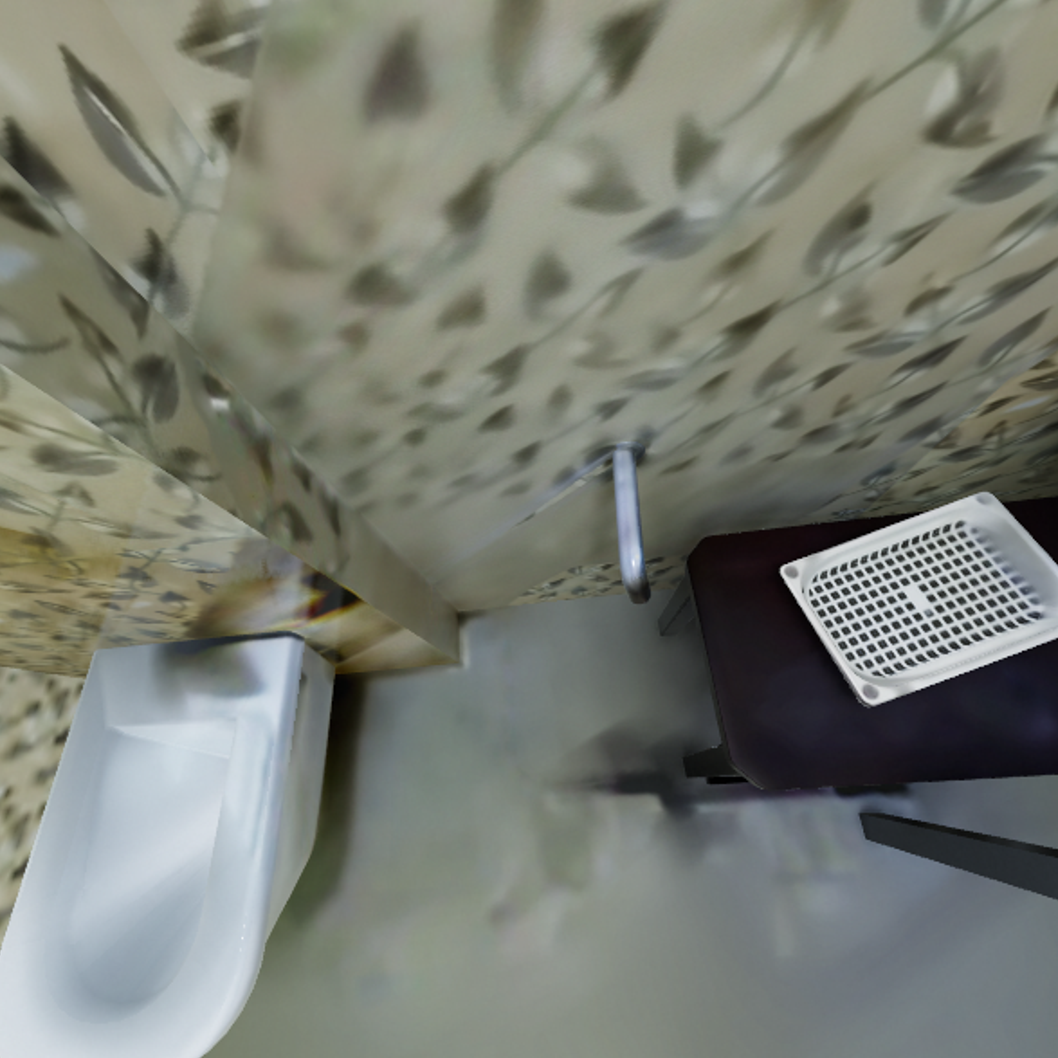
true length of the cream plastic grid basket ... 278 mm
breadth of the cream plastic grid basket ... 181 mm
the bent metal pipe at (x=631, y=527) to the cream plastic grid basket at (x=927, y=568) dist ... 379 mm
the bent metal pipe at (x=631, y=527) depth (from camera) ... 557 mm
